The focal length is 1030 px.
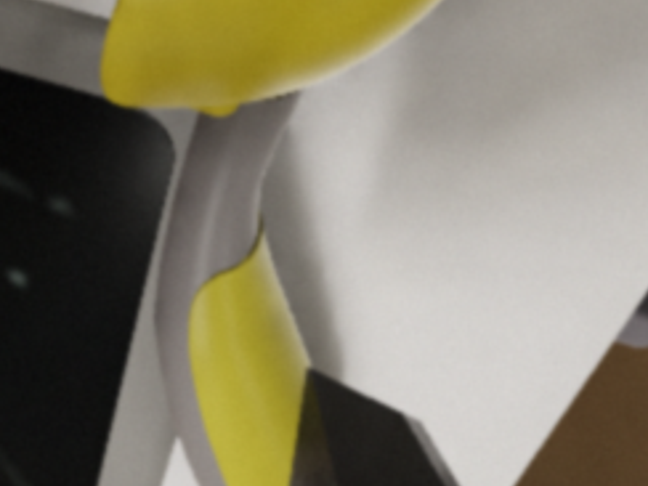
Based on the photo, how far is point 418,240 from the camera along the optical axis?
127 millimetres

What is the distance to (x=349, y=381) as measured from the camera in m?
0.14

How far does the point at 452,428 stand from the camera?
5.78 inches

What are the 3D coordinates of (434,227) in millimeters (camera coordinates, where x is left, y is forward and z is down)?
(-12, 126, -2)

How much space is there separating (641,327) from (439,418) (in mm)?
46

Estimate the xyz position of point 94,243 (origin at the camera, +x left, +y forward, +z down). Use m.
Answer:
(0.029, 0.130, 0.000)

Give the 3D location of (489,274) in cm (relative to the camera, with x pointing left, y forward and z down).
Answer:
(-1.9, 12.9, 0.4)

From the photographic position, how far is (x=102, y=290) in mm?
135

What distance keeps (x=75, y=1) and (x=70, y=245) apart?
0.03 metres

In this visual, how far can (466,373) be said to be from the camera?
14.0cm

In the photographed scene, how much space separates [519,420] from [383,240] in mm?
34

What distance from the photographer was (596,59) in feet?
0.36

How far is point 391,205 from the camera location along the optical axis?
0.408ft

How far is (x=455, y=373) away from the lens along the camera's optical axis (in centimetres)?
14.0

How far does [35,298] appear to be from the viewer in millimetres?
138
